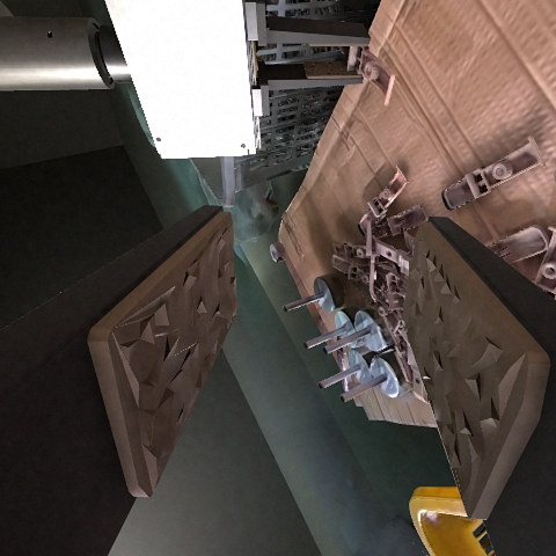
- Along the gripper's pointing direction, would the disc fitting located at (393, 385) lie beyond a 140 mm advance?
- Yes.
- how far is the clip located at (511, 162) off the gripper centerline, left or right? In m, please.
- 0.130 m right.
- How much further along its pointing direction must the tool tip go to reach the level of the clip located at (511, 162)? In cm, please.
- 19.6 cm.
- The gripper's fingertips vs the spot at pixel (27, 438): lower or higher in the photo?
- Higher.
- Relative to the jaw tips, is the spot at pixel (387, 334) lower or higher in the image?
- Lower.
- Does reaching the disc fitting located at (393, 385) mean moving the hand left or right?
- Right.
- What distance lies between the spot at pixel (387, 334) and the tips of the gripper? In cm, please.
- 39.4 cm.
